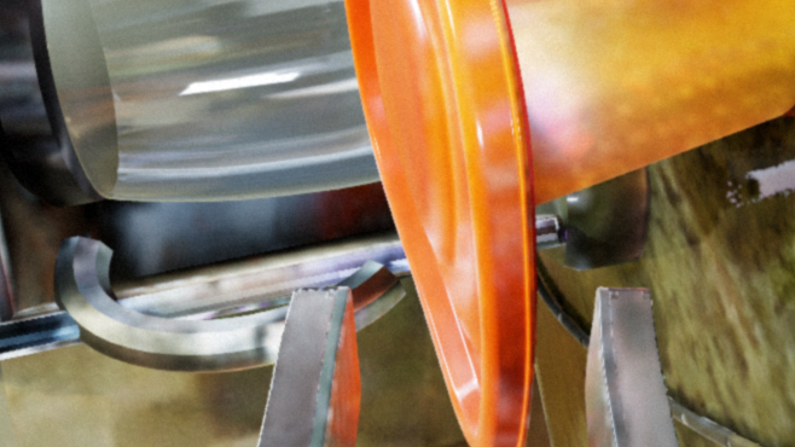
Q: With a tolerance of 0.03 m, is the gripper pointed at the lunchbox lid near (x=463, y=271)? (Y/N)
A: N.
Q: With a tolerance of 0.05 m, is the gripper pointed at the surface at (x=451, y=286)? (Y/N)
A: N.
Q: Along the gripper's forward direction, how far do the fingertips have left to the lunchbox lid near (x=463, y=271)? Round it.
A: Approximately 0.07 m.
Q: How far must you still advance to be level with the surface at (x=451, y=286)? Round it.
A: Approximately 0.09 m.
